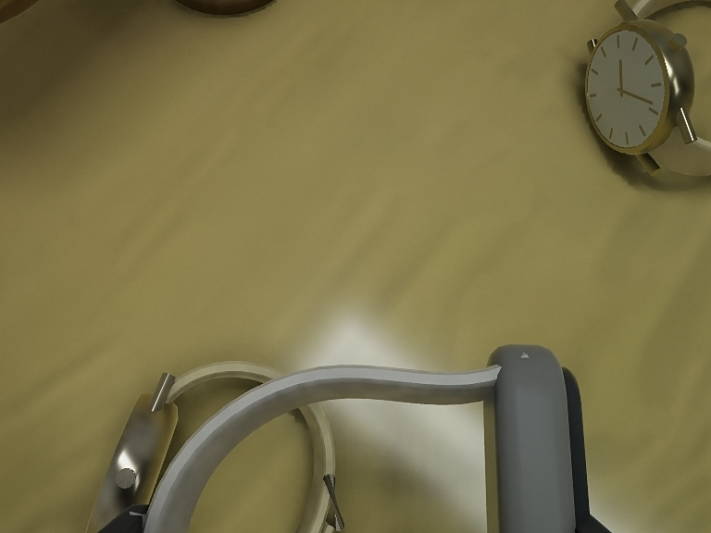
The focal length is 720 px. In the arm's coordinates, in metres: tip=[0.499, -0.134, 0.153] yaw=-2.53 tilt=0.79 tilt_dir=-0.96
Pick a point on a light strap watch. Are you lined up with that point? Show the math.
Light strap watch: pixel (130, 462)
Spot straight below the gripper: (355, 531)
Gap right in the image ≈ -0.041 m
Gap up in the image ≈ 0.012 m
Image right, in the arm's axes = (cos(yaw), sin(yaw)) = (cos(-2.53), sin(-2.53)) = (-0.819, -0.574)
Image up, in the arm's axes = (-sin(yaw), cos(yaw)) = (0.574, -0.819)
Move = gap right × image right + gap up × image up = -0.041 × (-0.819, -0.574) + 0.012 × (0.574, -0.819) = (0.040, 0.014) m
Goal = tip + move = (0.499, -0.134) + (0.040, 0.014) = (0.539, -0.120) m
Length of the move = √(0.040² + 0.014²) = 0.042 m
Lined up (within 0.02 m)? 0.042 ≥ 0.02, so no
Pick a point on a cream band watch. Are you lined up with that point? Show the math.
Cream band watch: pixel (627, 99)
Spot straight below the gripper: (355, 531)
Gap right in the image ≈ 0.066 m
Gap up in the image ≈ 0.098 m
Image right, in the arm's axes = (cos(yaw), sin(yaw)) = (cos(-2.53), sin(-2.53)) = (-0.819, -0.574)
Image up, in the arm's axes = (-sin(yaw), cos(yaw)) = (0.574, -0.819)
Move = gap right × image right + gap up × image up = 0.066 × (-0.819, -0.574) + 0.098 × (0.574, -0.819) = (0.002, -0.118) m
Goal = tip + move = (0.499, -0.134) + (0.002, -0.118) = (0.501, -0.252) m
Length of the move = √(0.002² + (-0.118)²) = 0.118 m
Lined up (within 0.02 m)? 0.118 ≥ 0.02, so no
